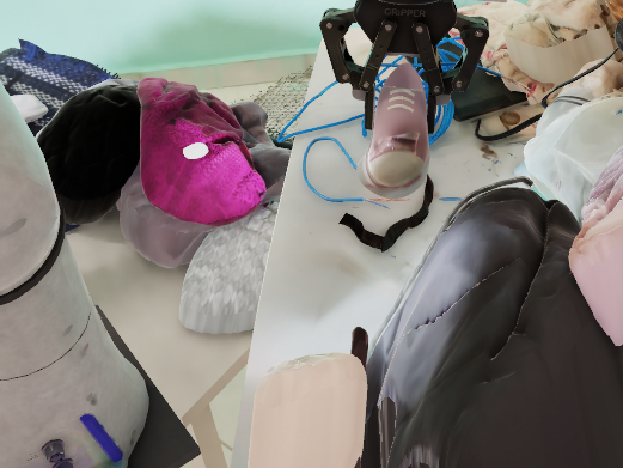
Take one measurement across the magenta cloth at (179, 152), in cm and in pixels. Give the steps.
Physical size ~ 15.8 cm
Edges: (140, 154), (248, 149)
Size in pixels = sqrt((248 - 140)**2 + (154 - 149)**2) = 108 px
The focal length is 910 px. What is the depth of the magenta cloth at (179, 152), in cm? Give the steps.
Distance from the camera = focal length * physical size / size in pixels = 910 * 15.8 / 108 = 133.1 cm
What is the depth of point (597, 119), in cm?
86.2
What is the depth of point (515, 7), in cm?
121.1
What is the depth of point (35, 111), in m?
1.731
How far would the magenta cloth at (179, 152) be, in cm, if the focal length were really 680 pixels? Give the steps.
Distance from the camera = focal length * physical size / size in pixels = 680 * 15.8 / 108 = 99.5 cm
